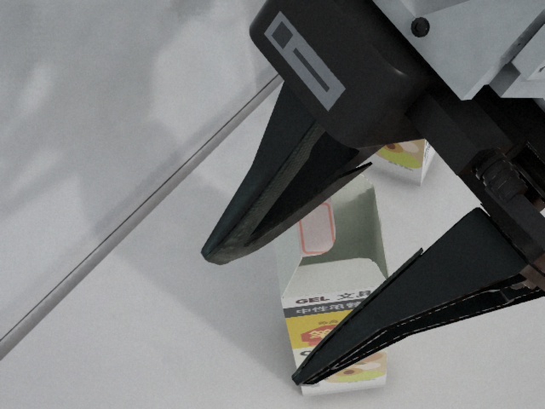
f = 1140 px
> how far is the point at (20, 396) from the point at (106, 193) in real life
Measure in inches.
4.9 inches.
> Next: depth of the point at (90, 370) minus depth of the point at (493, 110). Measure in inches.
13.8 inches.
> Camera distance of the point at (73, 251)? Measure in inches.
26.2 inches.
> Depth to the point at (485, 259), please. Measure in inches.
11.7 inches.
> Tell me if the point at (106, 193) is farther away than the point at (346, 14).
Yes.
